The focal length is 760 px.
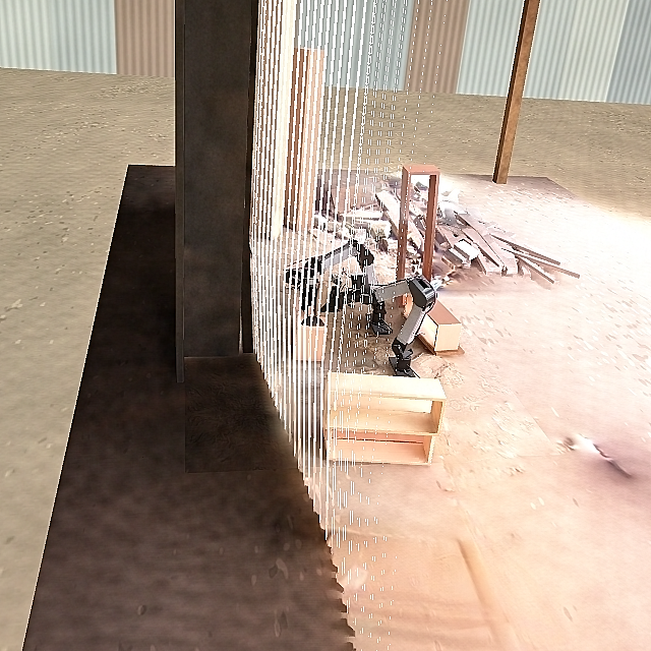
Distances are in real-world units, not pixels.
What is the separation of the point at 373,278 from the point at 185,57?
131.6 cm

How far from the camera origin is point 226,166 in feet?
9.678

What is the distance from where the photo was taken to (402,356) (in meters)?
3.229

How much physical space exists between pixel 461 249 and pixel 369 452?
213.7 centimetres

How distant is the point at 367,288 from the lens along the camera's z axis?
10.770 ft

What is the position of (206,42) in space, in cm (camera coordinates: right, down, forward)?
(-42.6, -101.8, 274.3)

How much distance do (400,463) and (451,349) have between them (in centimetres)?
92.1

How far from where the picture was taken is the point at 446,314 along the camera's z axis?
3.504 meters

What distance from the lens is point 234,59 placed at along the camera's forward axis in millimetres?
2785

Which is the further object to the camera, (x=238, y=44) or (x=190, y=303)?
(x=190, y=303)

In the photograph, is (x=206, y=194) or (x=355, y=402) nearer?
(x=355, y=402)

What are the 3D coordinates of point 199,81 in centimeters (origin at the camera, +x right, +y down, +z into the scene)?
(-46.0, -89.3, 279.8)

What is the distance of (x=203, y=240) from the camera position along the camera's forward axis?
306.4 cm

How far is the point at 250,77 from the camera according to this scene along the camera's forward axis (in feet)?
9.354

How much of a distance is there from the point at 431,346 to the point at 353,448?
0.898 meters

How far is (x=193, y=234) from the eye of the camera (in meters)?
3.046

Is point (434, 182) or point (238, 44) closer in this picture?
point (238, 44)
